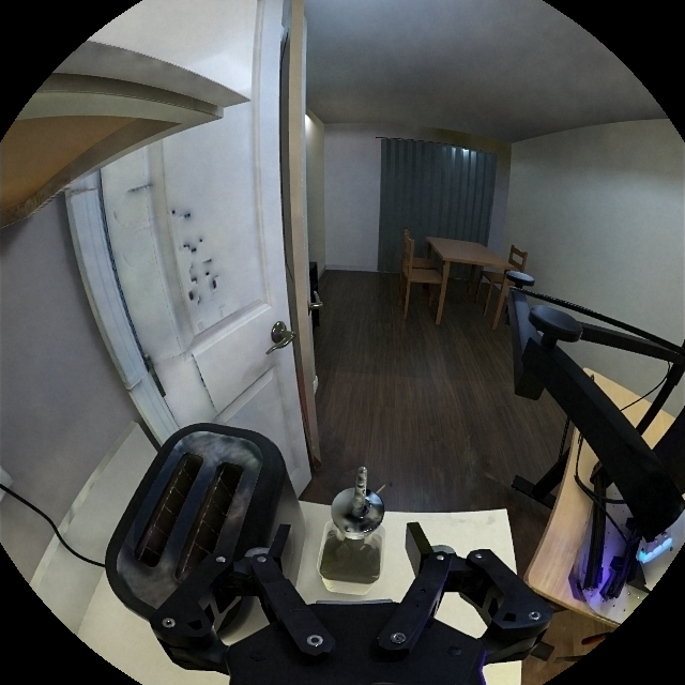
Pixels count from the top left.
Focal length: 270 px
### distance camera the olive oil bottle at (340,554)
about 16.1 centimeters

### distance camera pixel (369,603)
about 7.1 centimeters

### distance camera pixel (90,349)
about 28.6 centimeters

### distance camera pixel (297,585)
about 26.1 centimeters

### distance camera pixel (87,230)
about 23.6 centimeters

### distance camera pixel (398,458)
about 144.7 centimeters

